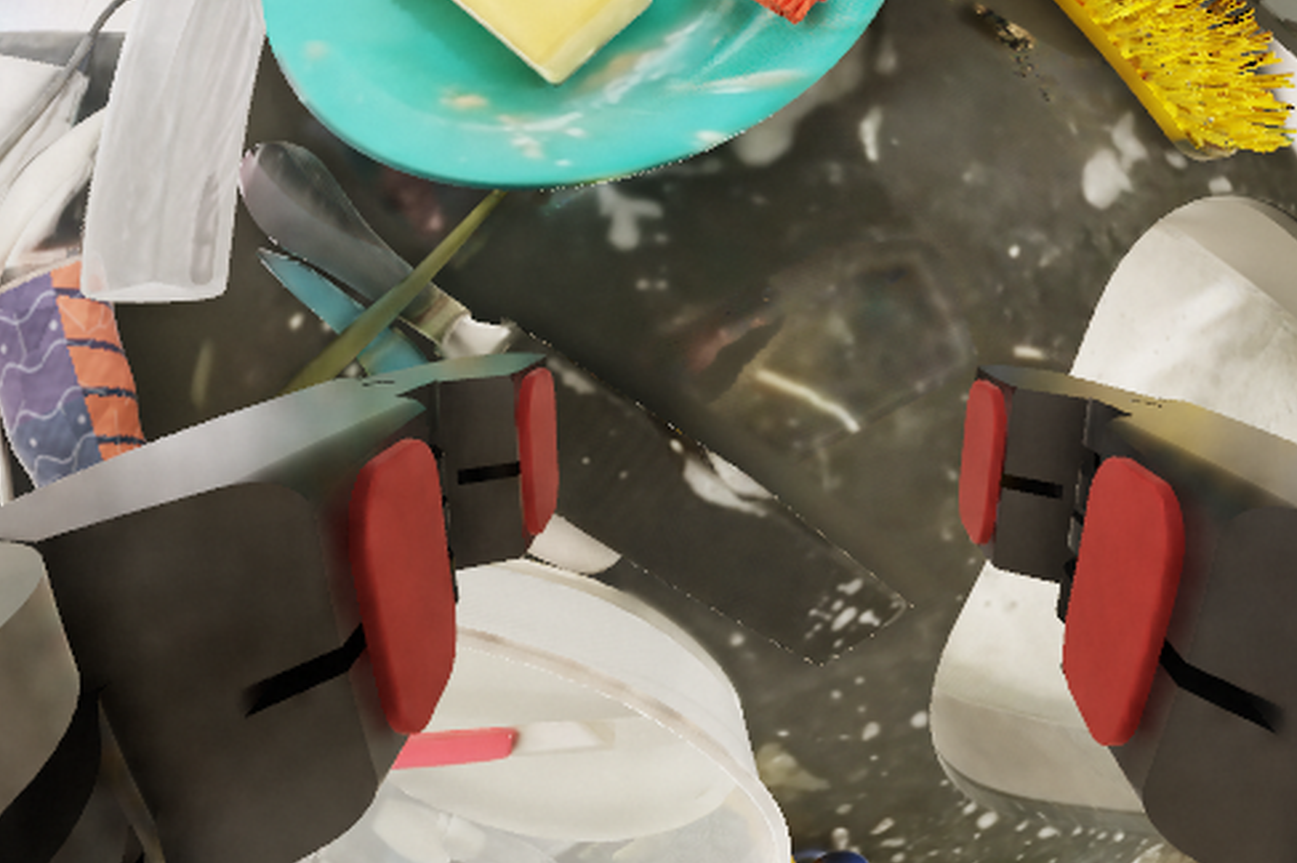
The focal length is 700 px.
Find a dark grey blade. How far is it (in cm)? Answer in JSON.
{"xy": [824, 613], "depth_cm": 27.5}
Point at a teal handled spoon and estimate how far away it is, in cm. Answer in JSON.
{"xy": [302, 281], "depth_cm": 21.5}
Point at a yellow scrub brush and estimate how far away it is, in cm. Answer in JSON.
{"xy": [1149, 17], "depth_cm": 17.9}
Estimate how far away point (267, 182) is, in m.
0.195
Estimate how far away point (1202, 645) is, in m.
0.060
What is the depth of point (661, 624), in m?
0.259
